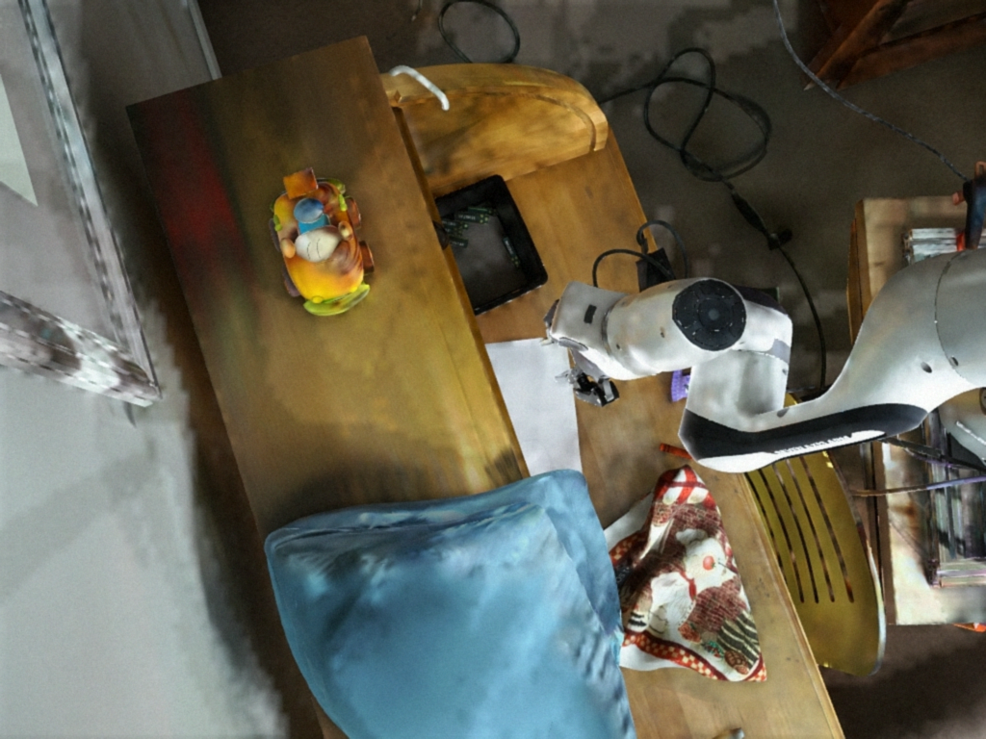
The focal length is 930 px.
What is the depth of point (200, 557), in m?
0.802
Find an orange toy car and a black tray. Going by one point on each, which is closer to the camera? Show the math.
Orange toy car: at (319, 218), depth: about 85.9 cm
Black tray: at (495, 280), depth: about 131.6 cm
Compare the depths: 85.9 < 131.6
Closer to the camera: orange toy car
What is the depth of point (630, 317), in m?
0.924
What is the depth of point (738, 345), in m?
0.898
